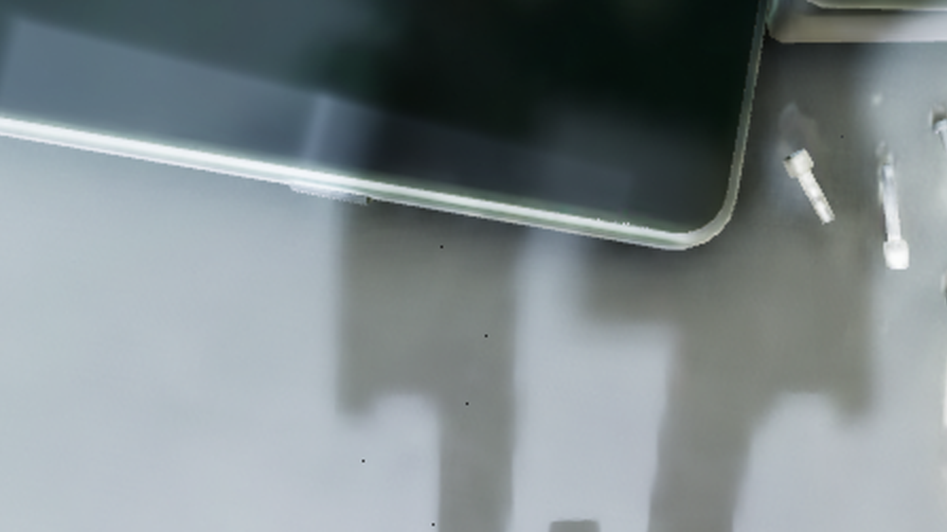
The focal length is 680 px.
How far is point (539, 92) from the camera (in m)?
0.126
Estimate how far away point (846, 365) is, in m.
0.142
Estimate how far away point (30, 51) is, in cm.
12.6
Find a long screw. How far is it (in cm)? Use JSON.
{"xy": [901, 259], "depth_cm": 13.5}
